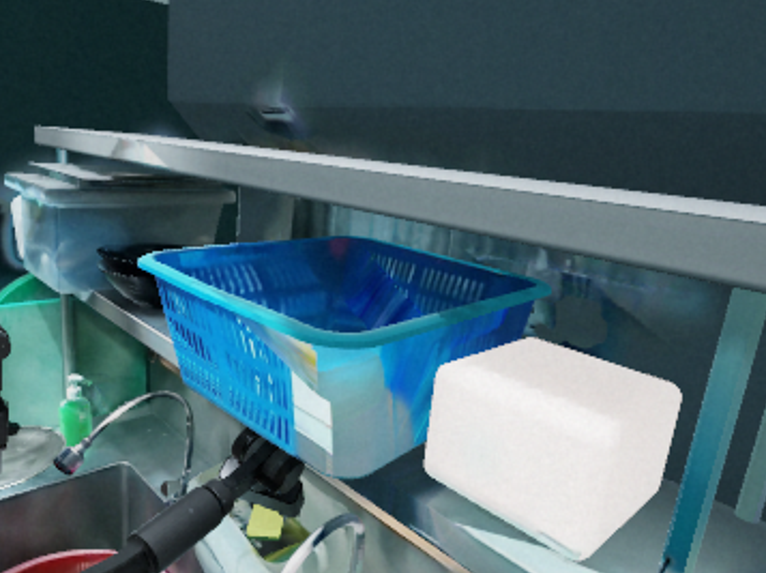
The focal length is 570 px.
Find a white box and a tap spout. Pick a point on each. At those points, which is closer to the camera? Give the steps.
White box: pixel (520, 406), depth ≈ 50.4 cm
Tap spout: pixel (69, 460), depth ≈ 103.1 cm
Compare the depths: 50.4 < 103.1
Closer: white box
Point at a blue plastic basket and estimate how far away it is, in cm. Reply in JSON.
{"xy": [295, 365], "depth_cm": 53.7}
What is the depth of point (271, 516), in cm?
106.8
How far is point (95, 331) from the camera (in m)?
1.474
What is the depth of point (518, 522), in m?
0.517
